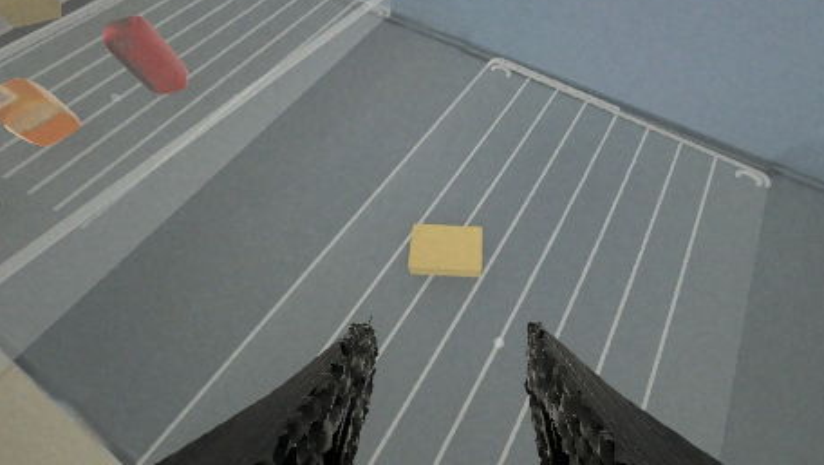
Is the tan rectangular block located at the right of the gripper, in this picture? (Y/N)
N
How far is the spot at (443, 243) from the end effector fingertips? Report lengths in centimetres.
5.8 cm
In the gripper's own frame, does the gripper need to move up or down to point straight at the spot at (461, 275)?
down
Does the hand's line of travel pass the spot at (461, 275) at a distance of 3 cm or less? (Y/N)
Y
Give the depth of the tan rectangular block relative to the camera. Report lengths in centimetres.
14.9 cm
